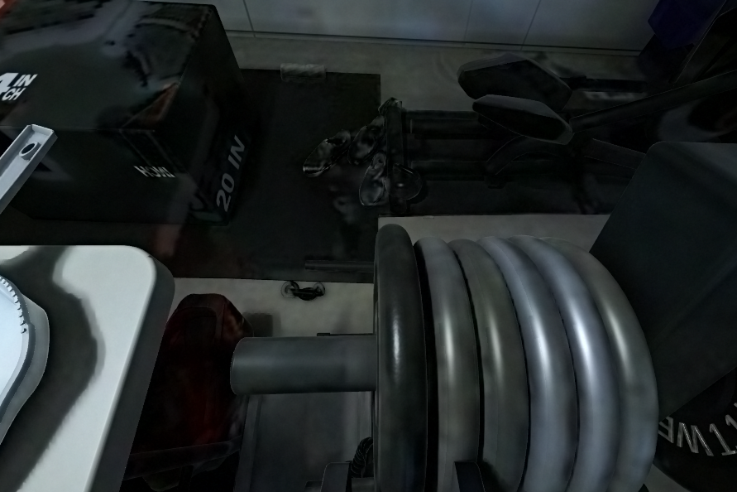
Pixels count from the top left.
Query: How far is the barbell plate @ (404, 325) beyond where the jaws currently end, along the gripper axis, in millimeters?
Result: 12 mm.
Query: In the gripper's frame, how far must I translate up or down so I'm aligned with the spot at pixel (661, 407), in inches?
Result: Down: 0.7 in.
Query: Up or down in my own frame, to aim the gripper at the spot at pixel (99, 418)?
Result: Down.
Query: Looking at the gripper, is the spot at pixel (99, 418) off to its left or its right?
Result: Left.
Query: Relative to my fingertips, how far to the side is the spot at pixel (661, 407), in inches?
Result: Right: 4.9 in.
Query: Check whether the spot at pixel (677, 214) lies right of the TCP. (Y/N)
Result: Y.
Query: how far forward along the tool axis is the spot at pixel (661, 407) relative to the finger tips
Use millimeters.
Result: 49 mm.
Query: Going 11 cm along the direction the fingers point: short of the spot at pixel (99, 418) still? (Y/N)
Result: Y.
